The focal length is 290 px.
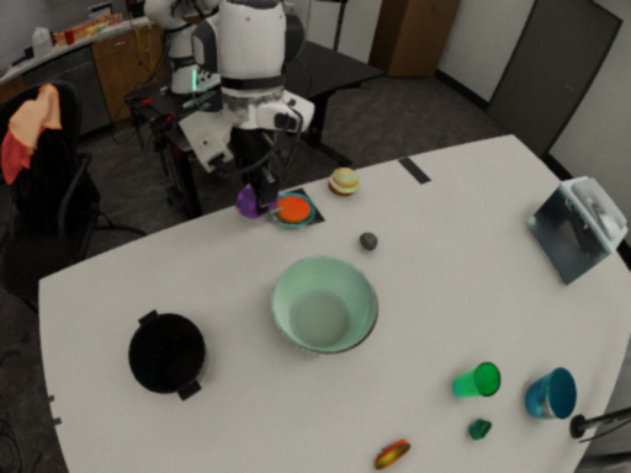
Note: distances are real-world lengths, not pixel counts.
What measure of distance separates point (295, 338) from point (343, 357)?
0.088m

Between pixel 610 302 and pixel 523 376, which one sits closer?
pixel 523 376

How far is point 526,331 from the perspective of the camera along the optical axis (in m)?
0.508

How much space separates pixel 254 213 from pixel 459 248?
1.545 ft

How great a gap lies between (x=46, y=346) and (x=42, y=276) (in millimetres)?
644

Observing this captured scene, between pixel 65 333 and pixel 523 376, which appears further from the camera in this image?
pixel 523 376

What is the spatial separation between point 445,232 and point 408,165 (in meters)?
0.240

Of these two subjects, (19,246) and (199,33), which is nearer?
(199,33)

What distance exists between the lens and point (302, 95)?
1.041m

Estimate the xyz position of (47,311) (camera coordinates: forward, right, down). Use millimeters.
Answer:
(386, -542, 151)

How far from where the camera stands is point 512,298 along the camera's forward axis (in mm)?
557

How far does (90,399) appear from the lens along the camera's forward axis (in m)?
0.322

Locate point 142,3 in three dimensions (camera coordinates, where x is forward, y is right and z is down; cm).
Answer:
(77.3, -73.9, -99.6)

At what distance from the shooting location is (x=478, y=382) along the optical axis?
412 mm

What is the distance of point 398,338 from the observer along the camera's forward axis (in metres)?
0.478

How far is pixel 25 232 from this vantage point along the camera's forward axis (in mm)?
789

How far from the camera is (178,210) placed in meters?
1.550
